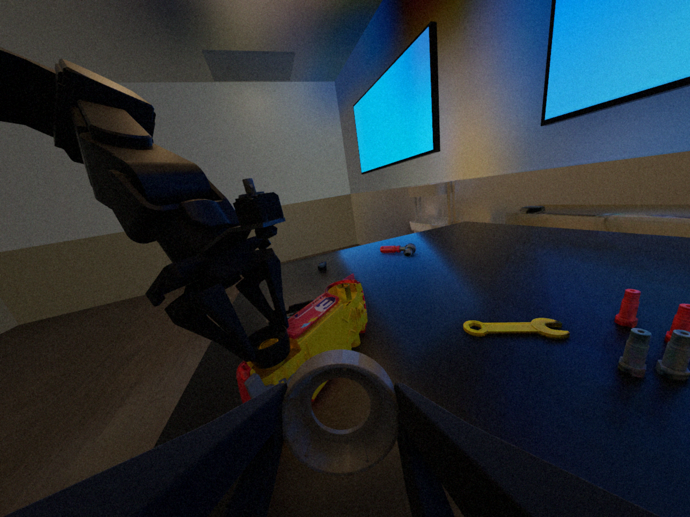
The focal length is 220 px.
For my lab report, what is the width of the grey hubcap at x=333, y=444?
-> 0.04 meters.
